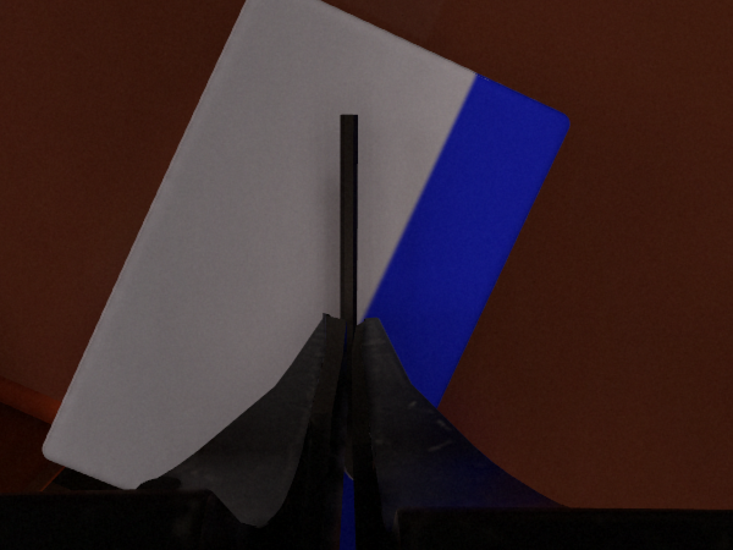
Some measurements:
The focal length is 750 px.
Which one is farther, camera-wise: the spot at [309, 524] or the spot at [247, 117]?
the spot at [247, 117]
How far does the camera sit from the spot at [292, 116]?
168 millimetres
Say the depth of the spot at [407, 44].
169 millimetres
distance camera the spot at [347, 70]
168 millimetres
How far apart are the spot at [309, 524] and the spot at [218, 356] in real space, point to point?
85 millimetres
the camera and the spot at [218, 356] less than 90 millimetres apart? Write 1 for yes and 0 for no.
0
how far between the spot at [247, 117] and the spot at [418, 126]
38 millimetres
